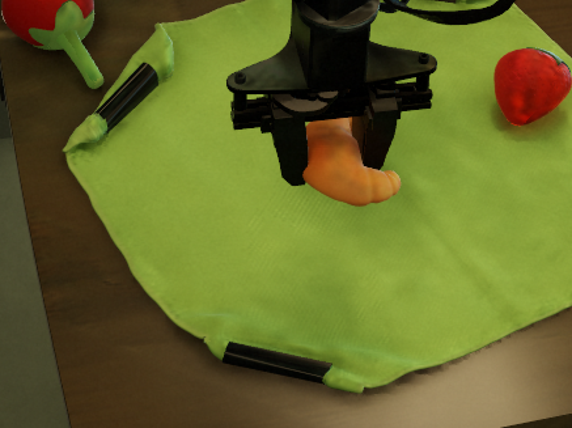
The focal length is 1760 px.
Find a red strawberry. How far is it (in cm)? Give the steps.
Position in the image: (528, 85)
Endpoints: (496, 99), (566, 64)
Size in the image = √((566 − 496)² + (99 − 64)²) = 78 px
True size ≈ 4.5 cm
Distance from the camera = focal length × true size / size in the image = 1760 × 4.5 / 78 = 101.5 cm
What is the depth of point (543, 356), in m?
0.887
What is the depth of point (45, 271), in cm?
90.4
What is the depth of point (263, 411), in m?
0.850
